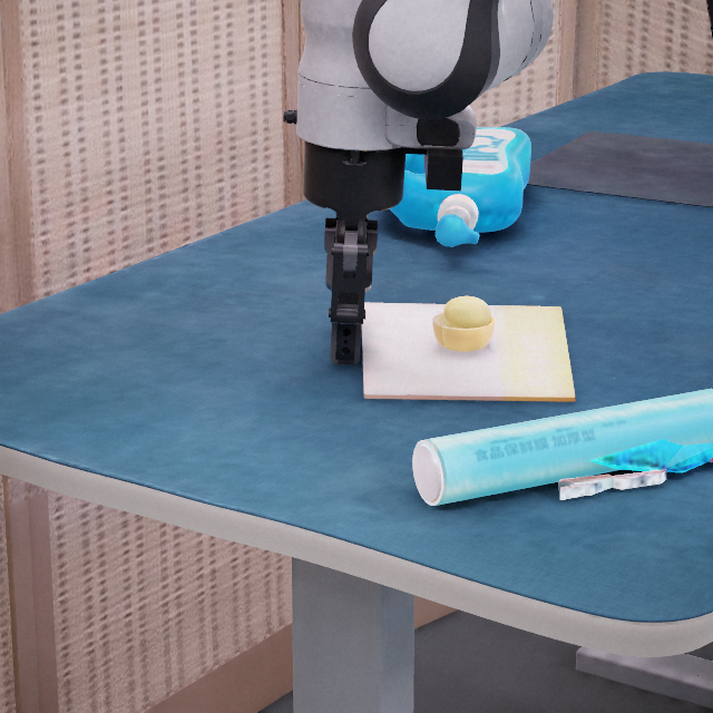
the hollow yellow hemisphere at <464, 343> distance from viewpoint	156 cm
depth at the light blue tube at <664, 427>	135 cm
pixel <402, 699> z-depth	158 cm
